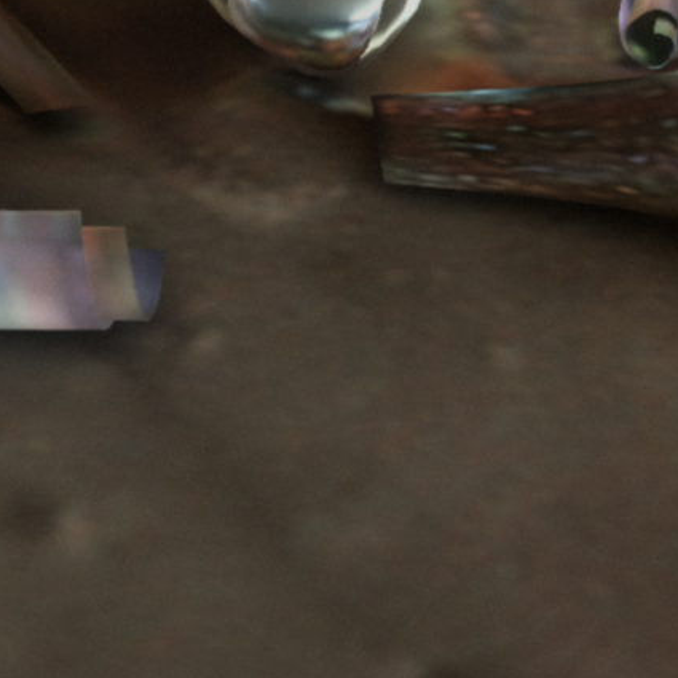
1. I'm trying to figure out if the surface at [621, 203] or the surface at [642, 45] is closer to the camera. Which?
The surface at [621, 203]
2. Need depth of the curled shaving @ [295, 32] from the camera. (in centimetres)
16.5 cm
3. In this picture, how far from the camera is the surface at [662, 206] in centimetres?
14.2 cm
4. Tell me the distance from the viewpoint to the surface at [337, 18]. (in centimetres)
16.8 cm
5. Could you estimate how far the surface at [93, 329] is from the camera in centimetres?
12.9 cm
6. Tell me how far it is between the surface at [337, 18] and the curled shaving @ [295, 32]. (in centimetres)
0.6 cm
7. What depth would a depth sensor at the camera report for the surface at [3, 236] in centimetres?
12.8 cm
